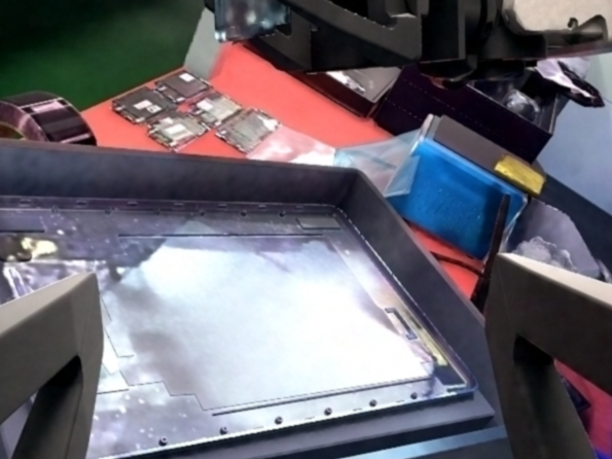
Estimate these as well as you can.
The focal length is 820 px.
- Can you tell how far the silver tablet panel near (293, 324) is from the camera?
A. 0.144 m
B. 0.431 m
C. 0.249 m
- B. 0.431 m
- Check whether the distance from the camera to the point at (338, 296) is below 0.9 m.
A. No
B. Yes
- B. Yes
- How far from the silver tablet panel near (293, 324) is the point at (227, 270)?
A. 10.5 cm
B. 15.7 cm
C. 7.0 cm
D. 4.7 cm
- D. 4.7 cm
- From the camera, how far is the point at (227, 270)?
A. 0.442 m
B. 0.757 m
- A. 0.442 m
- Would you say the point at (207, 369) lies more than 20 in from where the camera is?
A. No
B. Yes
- A. No
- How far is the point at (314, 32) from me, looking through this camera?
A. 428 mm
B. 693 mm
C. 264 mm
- A. 428 mm
